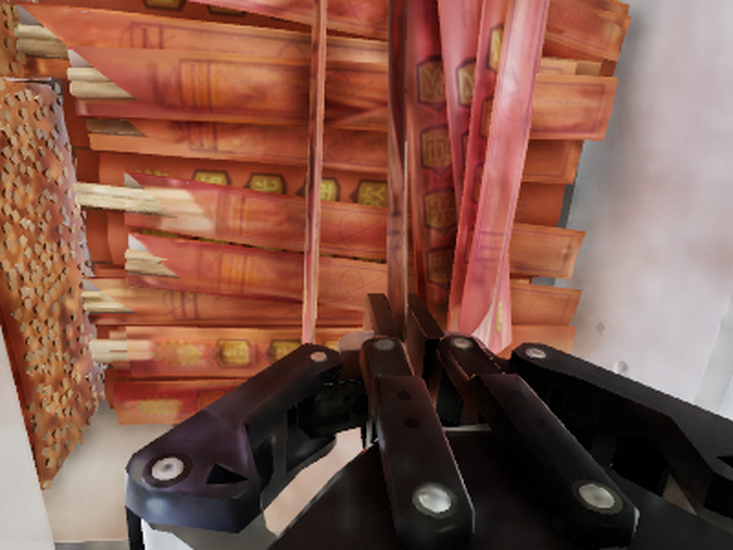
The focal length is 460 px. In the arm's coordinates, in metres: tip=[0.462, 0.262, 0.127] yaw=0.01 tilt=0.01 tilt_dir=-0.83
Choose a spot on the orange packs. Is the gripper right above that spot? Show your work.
Orange packs: pixel (316, 213)
Spot straight below the gripper: (369, 273)
Error right in the picture ~ -0.027 m
Error up in the picture ~ 0.034 m
Picture right, in the arm's axes = (cos(yaw), sin(yaw)) = (cos(0.01), sin(0.01)) = (1.000, 0.010)
Picture up, in the arm's axes = (-sin(yaw), cos(yaw)) = (-0.010, 1.000)
Move = error right * picture right + error up * picture up = -0.027 * (1.000, 0.010) + 0.034 * (-0.010, 1.000) = (-0.027, 0.034) m
New position = tip + move = (0.462, 0.262) + (-0.027, 0.034) = (0.435, 0.296) m
Distance to move = sqrt((-0.027)**2 + 0.034**2) = 0.043 m
Lined up (within 0.02 m)? 0.043 >= 0.02, so no
